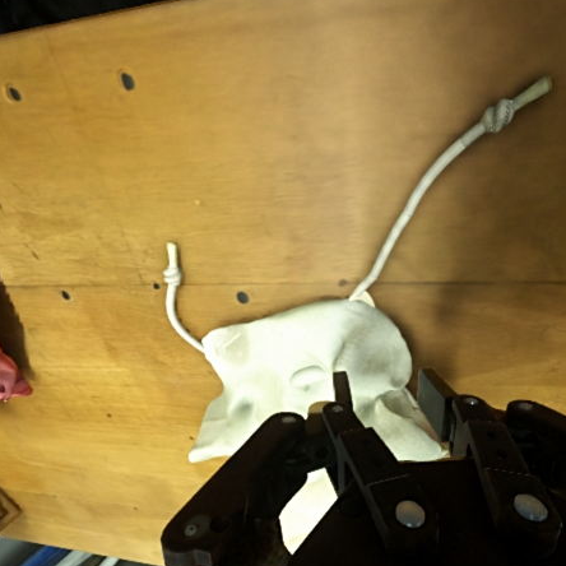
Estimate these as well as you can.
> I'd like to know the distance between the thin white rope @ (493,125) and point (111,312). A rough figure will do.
30cm.
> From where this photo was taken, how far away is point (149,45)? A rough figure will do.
22cm.
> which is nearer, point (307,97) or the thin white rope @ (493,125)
The thin white rope @ (493,125).
